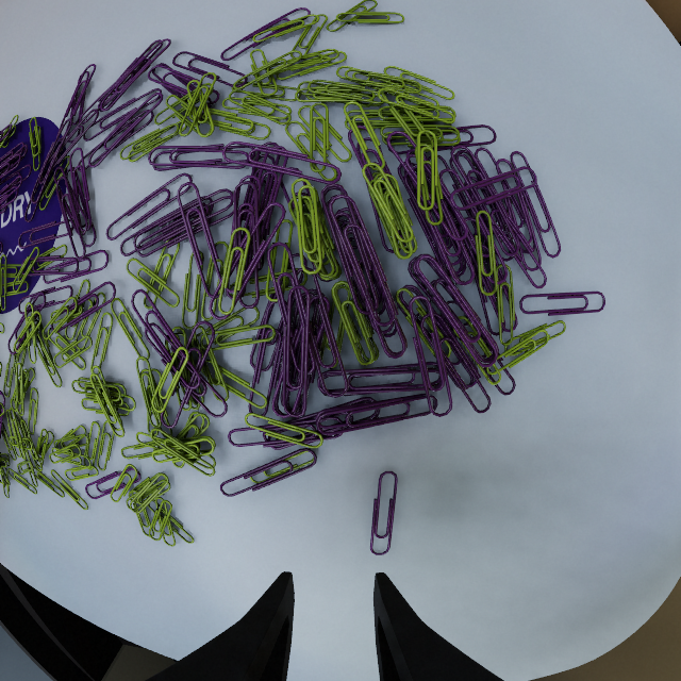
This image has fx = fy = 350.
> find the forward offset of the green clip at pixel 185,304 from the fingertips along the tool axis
Looks like 2.0 inches.
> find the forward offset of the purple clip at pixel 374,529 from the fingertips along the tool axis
Looks like 1.9 inches.
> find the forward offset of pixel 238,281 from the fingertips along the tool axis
Looks like 1.7 inches.
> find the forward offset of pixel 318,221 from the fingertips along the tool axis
Looks like 1.5 inches.
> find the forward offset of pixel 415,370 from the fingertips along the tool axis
Looks like 1.8 inches.
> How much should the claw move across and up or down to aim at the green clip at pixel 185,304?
Adjust 2.4 inches to the left and 3.5 inches up.
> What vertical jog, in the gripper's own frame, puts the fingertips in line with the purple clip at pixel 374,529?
In the tool frame, the vertical correction needed to align with the purple clip at pixel 374,529 is 0.5 inches down.
